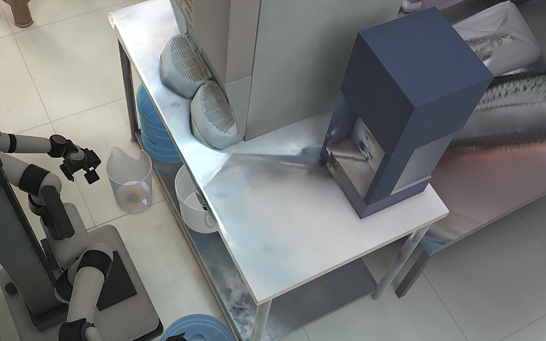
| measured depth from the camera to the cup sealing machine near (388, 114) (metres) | 1.62 |
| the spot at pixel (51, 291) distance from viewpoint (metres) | 2.15 |
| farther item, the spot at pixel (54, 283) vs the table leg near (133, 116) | table leg near (133, 116) |
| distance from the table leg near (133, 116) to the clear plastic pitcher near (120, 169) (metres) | 0.24 |
